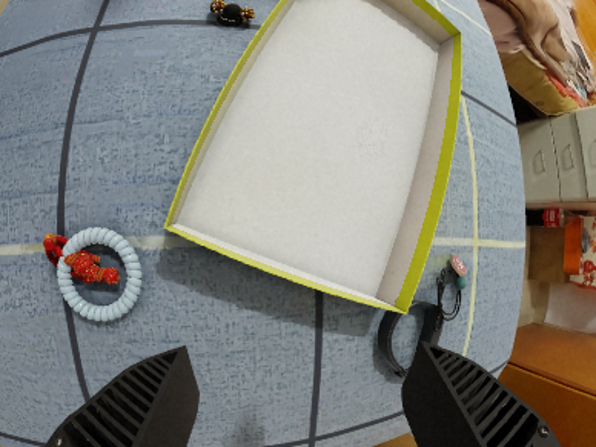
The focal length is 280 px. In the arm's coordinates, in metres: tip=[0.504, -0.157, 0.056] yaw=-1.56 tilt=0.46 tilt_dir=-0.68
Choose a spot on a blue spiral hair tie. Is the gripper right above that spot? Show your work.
Blue spiral hair tie: at (131, 284)
Going straight down, the gripper lands at: (254, 298)
Error right in the image ≈ -0.075 m
Error up in the image ≈ 0.013 m
Image right, in the arm's axes = (cos(yaw), sin(yaw)) = (cos(-1.56), sin(-1.56)) = (0.011, -1.000)
Image up, in the arm's axes = (-sin(yaw), cos(yaw)) = (1.000, 0.011)
Move = error right * image right + error up * image up = -0.075 * (0.011, -1.000) + 0.013 * (1.000, 0.011) = (0.012, 0.075) m
Goal = tip + move = (0.504, -0.157) + (0.012, 0.075) = (0.516, -0.082) m
Length of the move = sqrt(0.012^2 + 0.075^2) = 0.076 m
Lined up (within 0.02 m)? 0.076 >= 0.02, so no
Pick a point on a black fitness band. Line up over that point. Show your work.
Black fitness band: at (387, 320)
Going straight down, the gripper lands at: (254, 298)
Error right in the image ≈ 0.097 m
Error up in the image ≈ -0.023 m
Image right, in the arm's axes = (cos(yaw), sin(yaw)) = (cos(-1.56), sin(-1.56)) = (0.011, -1.000)
Image up, in the arm's axes = (-sin(yaw), cos(yaw)) = (1.000, 0.011)
Move = error right * image right + error up * image up = 0.097 * (0.011, -1.000) + (-0.023) * (1.000, 0.011) = (-0.022, -0.097) m
Goal = tip + move = (0.504, -0.157) + (-0.022, -0.097) = (0.482, -0.254) m
Length of the move = sqrt((-0.022)^2 + (-0.097)^2) = 0.099 m
Lined up already (within 0.02 m)? 0.099 >= 0.02, so no
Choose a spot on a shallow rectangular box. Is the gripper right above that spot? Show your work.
Shallow rectangular box: at (297, 115)
Going straight down, the gripper lands at: (254, 298)
Error right in the image ≈ 0.027 m
Error up in the image ≈ 0.121 m
Image right, in the arm's axes = (cos(yaw), sin(yaw)) = (cos(-1.56), sin(-1.56)) = (0.011, -1.000)
Image up, in the arm's axes = (-sin(yaw), cos(yaw)) = (1.000, 0.011)
Move = error right * image right + error up * image up = 0.027 * (0.011, -1.000) + 0.121 * (1.000, 0.011) = (0.121, -0.026) m
Goal = tip + move = (0.504, -0.157) + (0.121, -0.026) = (0.625, -0.183) m
Length of the move = sqrt(0.121^2 + (-0.026)^2) = 0.124 m
Lined up (within 0.02 m)? 0.124 >= 0.02, so no
